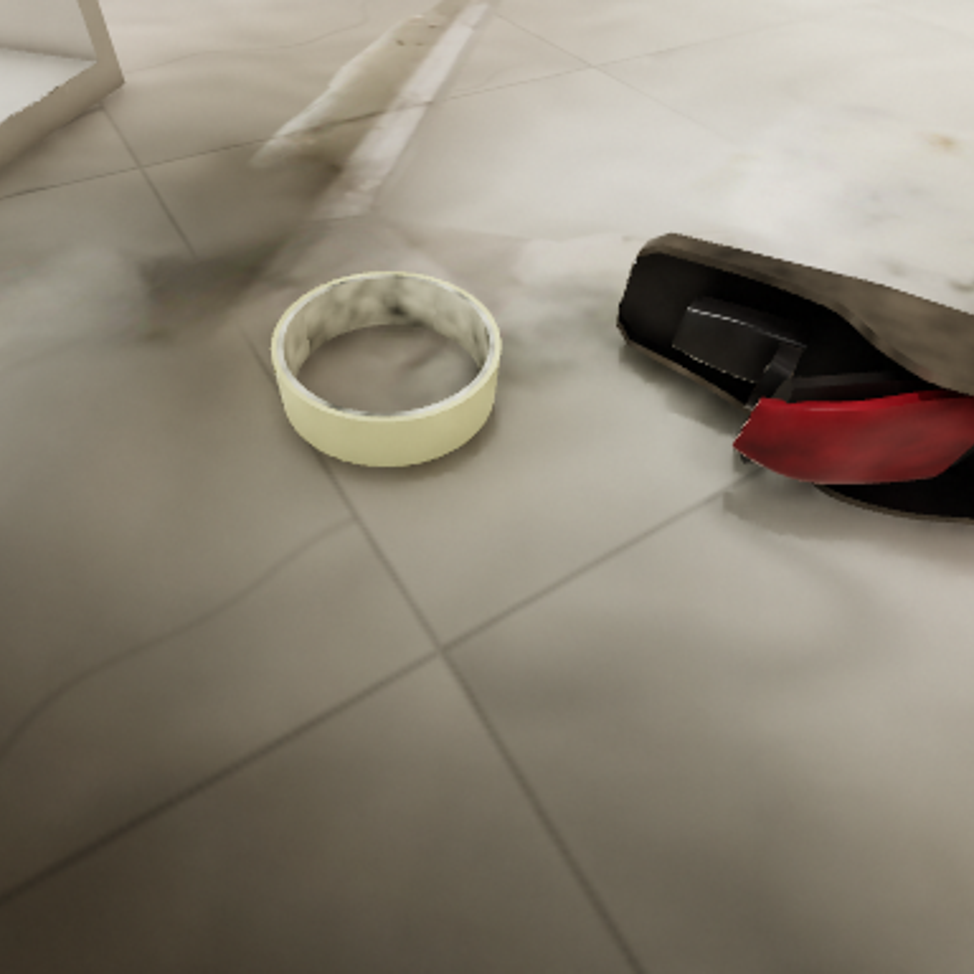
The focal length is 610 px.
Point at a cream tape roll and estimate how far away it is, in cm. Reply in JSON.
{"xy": [320, 313], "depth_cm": 24.4}
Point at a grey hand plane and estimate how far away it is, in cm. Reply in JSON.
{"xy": [790, 346], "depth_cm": 20.0}
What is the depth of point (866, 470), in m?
0.197
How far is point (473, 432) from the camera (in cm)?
22.5
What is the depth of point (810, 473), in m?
0.196
